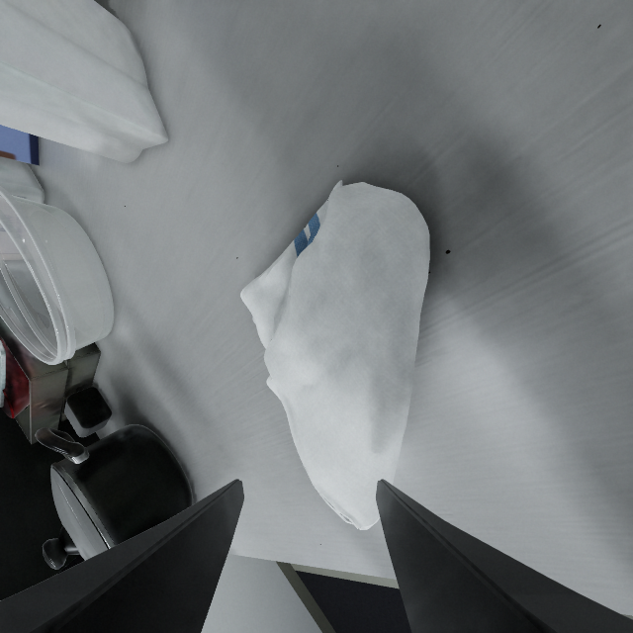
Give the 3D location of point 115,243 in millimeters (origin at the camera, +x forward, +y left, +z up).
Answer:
(283, 280, 101)

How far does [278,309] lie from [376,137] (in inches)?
4.75

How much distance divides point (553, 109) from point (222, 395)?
0.346m

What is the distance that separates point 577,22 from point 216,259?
0.246m

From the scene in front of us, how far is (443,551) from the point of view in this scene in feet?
0.140

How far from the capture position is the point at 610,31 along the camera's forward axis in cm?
7.8

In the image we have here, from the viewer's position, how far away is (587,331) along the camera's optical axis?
0.103m

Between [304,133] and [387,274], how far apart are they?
12.0cm

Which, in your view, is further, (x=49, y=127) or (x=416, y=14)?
(x=49, y=127)

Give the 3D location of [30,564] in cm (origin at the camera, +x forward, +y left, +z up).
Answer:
(50.0, 70.3, -60.8)

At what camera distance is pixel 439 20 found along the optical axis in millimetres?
97

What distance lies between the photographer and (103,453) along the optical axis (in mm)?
345

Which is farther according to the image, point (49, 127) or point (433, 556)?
point (49, 127)

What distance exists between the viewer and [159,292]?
266mm

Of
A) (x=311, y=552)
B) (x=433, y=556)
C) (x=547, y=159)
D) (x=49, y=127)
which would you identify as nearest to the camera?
(x=433, y=556)

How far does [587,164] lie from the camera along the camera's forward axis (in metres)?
0.089

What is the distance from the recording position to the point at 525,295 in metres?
0.109

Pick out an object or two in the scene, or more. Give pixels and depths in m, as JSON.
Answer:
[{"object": "white cloth", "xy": [328, 277], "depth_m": 0.096}, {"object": "dark cooking pot", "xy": [120, 488], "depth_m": 0.316}]
